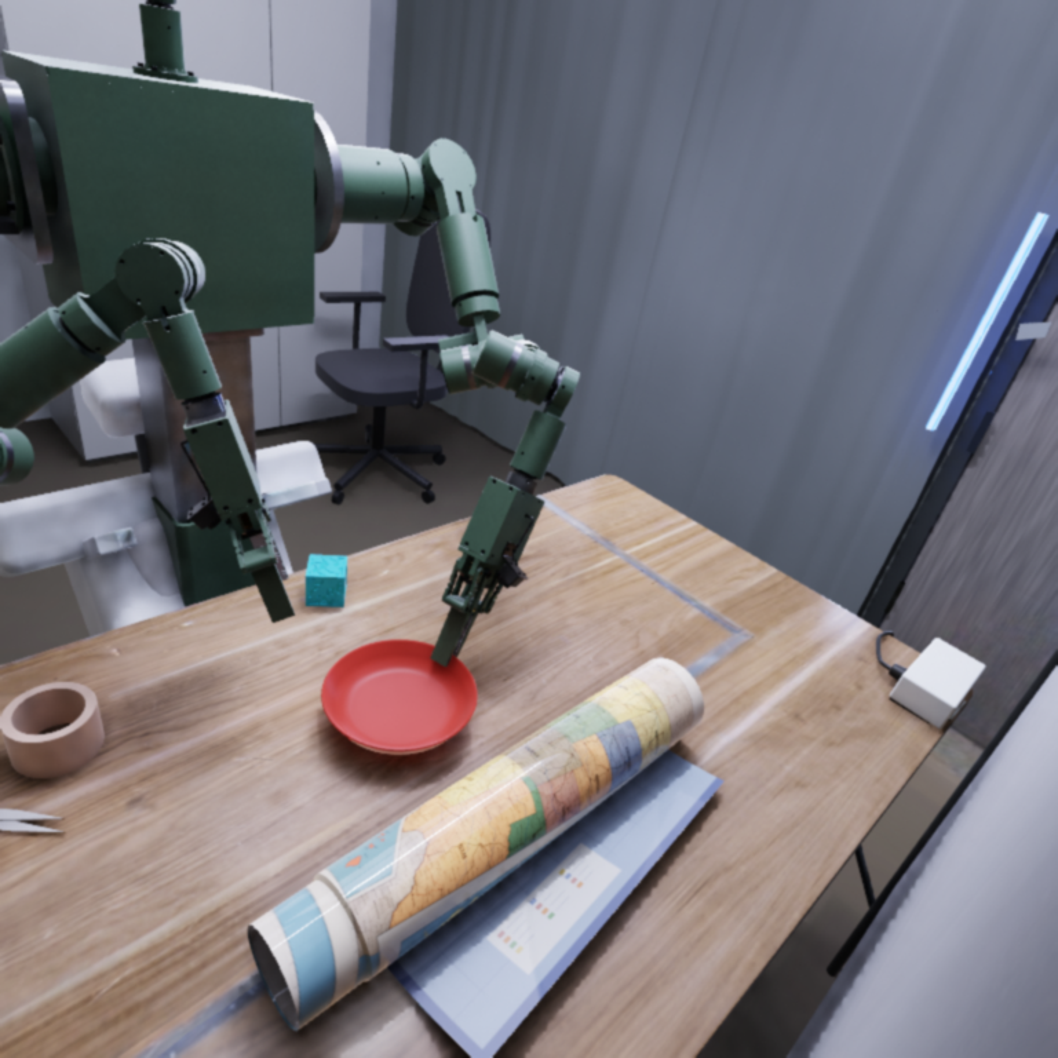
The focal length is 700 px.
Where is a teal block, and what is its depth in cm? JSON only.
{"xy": [323, 580], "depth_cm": 93.0}
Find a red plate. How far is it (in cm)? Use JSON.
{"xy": [402, 685], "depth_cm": 83.1}
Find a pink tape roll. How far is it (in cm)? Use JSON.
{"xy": [43, 754], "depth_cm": 65.7}
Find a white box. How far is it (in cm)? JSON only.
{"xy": [925, 683], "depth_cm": 93.9}
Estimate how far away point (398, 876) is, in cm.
55.6
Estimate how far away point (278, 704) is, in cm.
79.6
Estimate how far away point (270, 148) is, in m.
0.89
